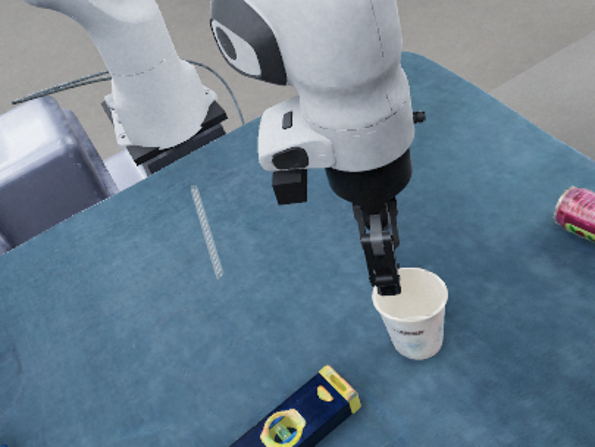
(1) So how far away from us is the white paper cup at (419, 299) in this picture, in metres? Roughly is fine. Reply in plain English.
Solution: That's 0.79 m.
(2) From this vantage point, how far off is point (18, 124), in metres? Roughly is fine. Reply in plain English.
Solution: 1.21 m or so.
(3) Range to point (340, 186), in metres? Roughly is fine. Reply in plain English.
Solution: Around 0.61 m.
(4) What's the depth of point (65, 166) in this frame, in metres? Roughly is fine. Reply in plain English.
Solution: 1.17 m from the camera.
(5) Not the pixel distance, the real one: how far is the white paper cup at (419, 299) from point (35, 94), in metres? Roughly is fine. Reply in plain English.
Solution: Best guess: 0.83 m.
